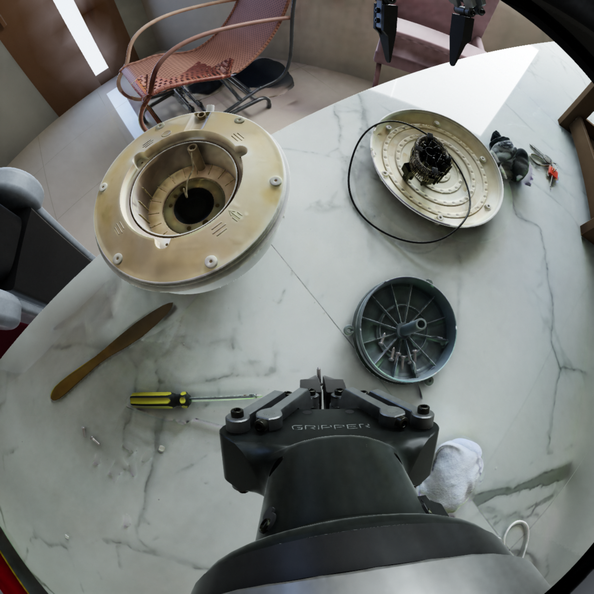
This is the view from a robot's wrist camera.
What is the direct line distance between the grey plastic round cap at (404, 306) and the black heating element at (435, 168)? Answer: I'd say 16.2 cm.
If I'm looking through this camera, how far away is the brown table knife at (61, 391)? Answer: Depth: 28.3 cm.
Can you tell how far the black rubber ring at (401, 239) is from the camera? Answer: It's 32.0 cm away.
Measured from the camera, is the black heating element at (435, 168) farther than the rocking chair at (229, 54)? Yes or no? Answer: no
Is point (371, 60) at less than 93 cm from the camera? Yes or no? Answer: no
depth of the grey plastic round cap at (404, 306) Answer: Looks like 30.7 cm.
